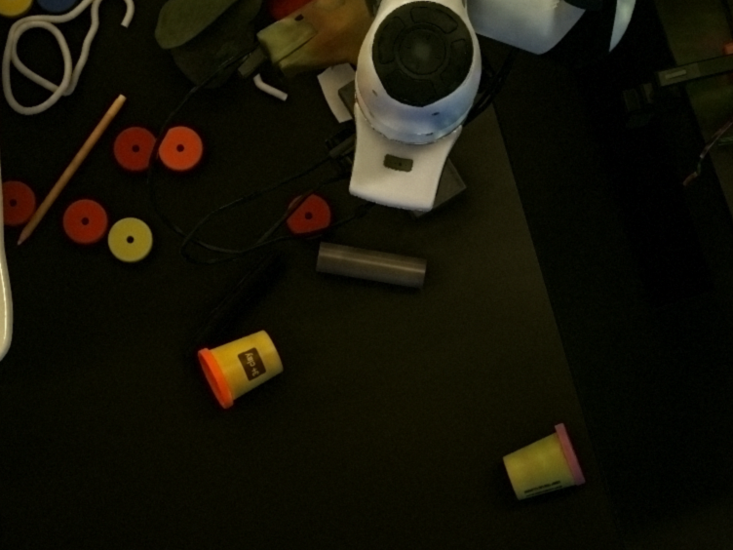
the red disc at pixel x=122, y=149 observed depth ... 2.18 m
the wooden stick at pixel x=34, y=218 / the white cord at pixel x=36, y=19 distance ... 0.17 m
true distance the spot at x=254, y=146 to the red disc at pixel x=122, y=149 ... 0.11 m
